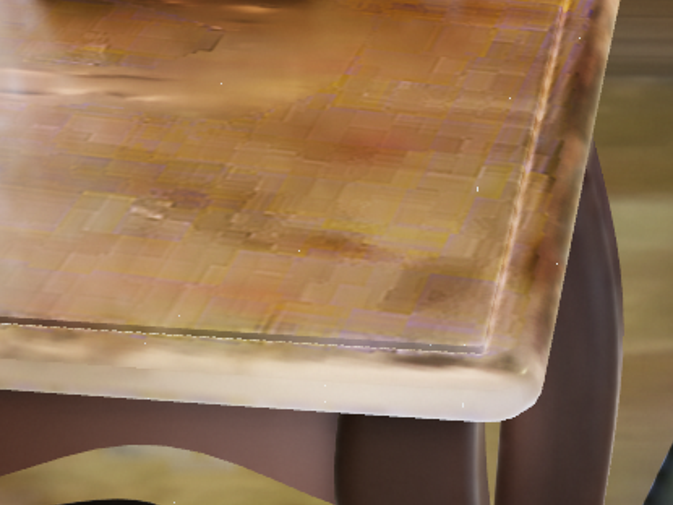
What is the direct line distance between pixel column 169, row 57 and pixel column 15, row 327?
a) 76.0 cm
b) 17.7 cm
c) 36.6 cm
-> b)
What is the direct line distance between pixel column 625, row 26 and pixel column 68, row 20?
a) 111.4 cm
b) 212.7 cm
c) 406.0 cm
-> a)
What is the direct line distance between pixel column 39, row 78 and pixel column 284, row 390?
a) 92.5 cm
b) 20.9 cm
c) 43.9 cm
d) 194.9 cm
-> b)
Farther one, pixel column 625, row 26 or pixel column 263, row 140?
a) pixel column 263, row 140
b) pixel column 625, row 26
-> b)
